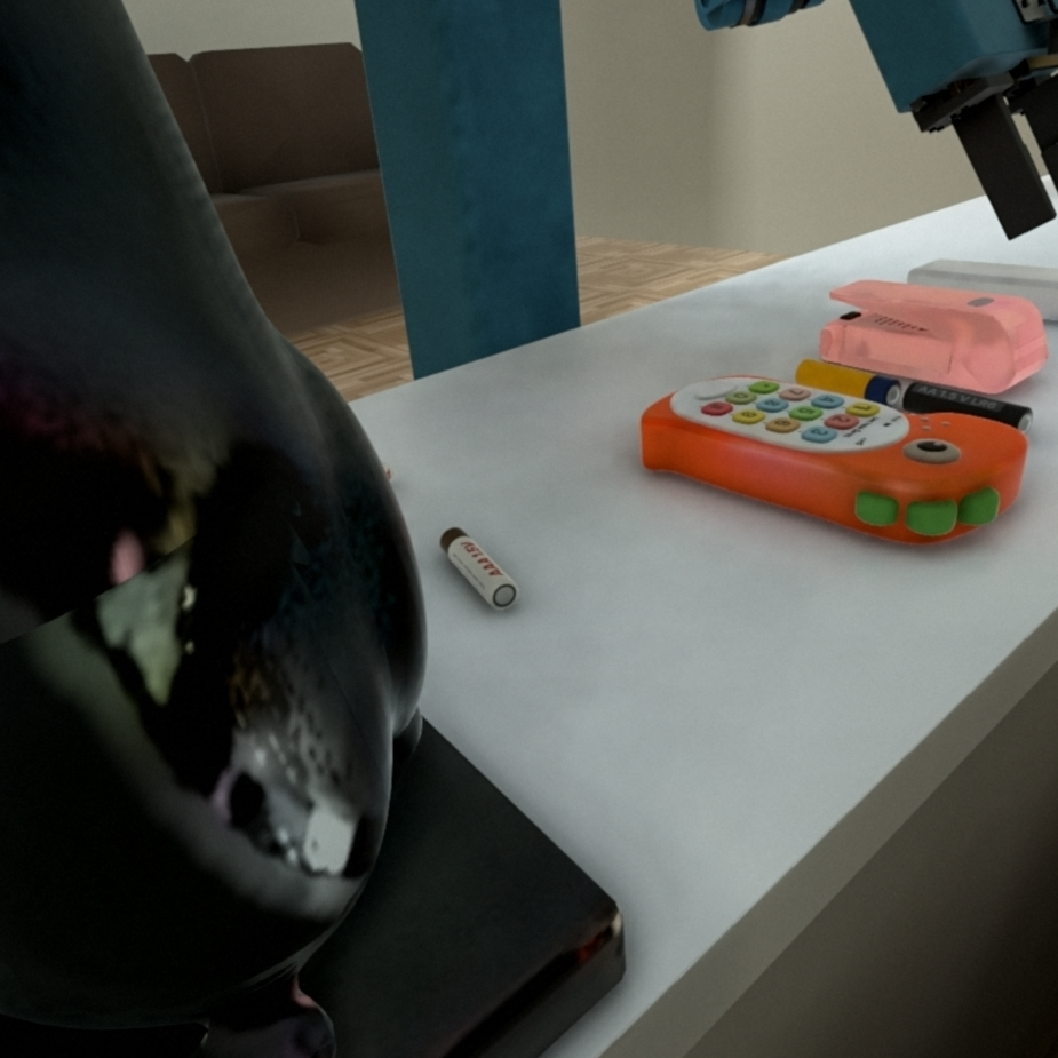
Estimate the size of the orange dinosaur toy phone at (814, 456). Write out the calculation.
Actual size ≈ 13.2 cm
Opposite edges: (640, 424), (1017, 494)
Size in the image = √((1017 - 640)² + (494 - 424)²) = 383 px
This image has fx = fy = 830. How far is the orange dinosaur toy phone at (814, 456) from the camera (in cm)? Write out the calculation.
Distance = focal length × actual size / size in the image = 830 × 13.2 / 383 = 28.6 cm
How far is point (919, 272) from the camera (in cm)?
51.2
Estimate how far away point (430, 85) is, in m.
0.710
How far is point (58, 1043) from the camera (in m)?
0.132
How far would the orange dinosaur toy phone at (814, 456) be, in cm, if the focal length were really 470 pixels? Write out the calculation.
Distance = focal length × actual size / size in the image = 470 × 13.2 / 383 = 16.2 cm
